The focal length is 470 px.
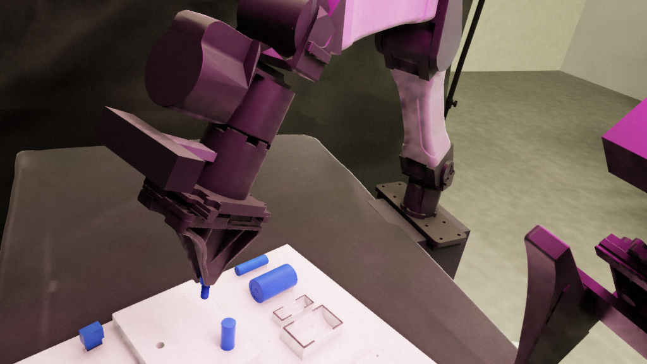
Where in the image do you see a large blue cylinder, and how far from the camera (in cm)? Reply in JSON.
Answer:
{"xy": [283, 273], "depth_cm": 62.2}

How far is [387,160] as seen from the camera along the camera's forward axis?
1.896 m

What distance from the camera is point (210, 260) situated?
0.438 m

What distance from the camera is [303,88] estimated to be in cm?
158.3

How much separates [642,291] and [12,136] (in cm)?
159.0

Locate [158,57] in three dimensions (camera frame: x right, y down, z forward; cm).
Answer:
(-11.7, -8.9, 33.3)

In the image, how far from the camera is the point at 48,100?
1.358 meters

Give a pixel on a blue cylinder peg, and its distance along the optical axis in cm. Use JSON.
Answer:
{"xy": [225, 340], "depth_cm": 51.6}

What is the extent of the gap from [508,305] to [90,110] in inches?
64.25

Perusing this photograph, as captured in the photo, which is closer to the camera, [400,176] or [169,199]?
[169,199]

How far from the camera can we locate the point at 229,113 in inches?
13.84

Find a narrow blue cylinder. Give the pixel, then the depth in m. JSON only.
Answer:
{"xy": [244, 266], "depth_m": 0.651}

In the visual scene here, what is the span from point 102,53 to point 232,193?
3.752 feet

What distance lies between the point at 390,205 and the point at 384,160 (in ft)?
3.310

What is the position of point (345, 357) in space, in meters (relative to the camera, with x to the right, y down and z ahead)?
(0.026, 0.208, 0.554)

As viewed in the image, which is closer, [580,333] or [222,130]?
[580,333]

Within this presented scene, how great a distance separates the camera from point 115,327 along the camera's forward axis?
548 millimetres

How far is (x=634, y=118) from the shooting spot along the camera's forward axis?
18.4cm

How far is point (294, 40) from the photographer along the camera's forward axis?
14.35 inches

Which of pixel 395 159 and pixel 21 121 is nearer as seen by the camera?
pixel 21 121
